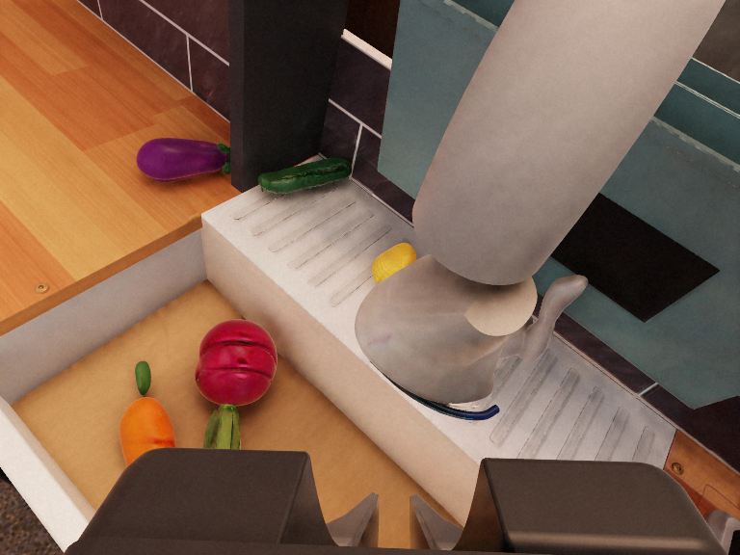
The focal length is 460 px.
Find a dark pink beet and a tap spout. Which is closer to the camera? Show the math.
Dark pink beet: at (251, 350), depth ≈ 29.0 cm
Tap spout: at (508, 181), depth ≈ 6.7 cm
Depths: 6.7 < 29.0
Closer to the camera: tap spout
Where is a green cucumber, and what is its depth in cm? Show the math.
Location: (294, 182)
Edge pixels: (260, 186), (351, 165)
Span in the image = √((351 − 260)² + (186 − 165)²) = 93 px
Actual span ≈ 7.1 cm
Depth = focal length × actual span ÷ span in the image = 460 × 7.1 ÷ 93 = 35.1 cm
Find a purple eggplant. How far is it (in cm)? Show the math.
Location: (165, 157)
Edge pixels: (183, 138), (183, 178)
Span in the image = 178 − 138 = 40 px
Actual span ≈ 2.7 cm
Depth = focal length × actual span ÷ span in the image = 460 × 2.7 ÷ 40 = 31.1 cm
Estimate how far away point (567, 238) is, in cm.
23.1
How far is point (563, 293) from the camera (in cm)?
21.2
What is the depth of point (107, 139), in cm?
33.5
